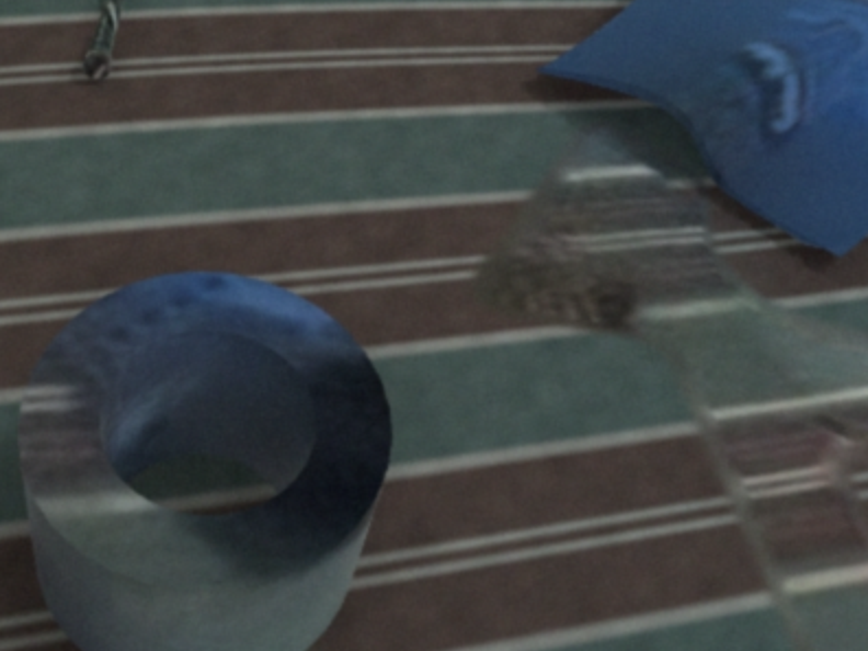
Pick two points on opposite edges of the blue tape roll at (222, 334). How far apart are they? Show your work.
True size ≈ 6.4 cm
Edges: (20, 421), (365, 536)
Size in the image = √((365 − 20)² + (536 − 421)²) = 364 px
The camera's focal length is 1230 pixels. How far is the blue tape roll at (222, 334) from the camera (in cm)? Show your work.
Distance = focal length × true size ÷ size in the image = 1230 × 6.4 ÷ 364 = 21.6 cm
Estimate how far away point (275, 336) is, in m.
0.235
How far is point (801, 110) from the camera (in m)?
0.344
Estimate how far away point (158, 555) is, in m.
0.204
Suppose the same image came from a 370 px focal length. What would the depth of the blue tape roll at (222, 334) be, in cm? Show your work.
Distance = focal length × true size ÷ size in the image = 370 × 6.4 ÷ 364 = 6.5 cm
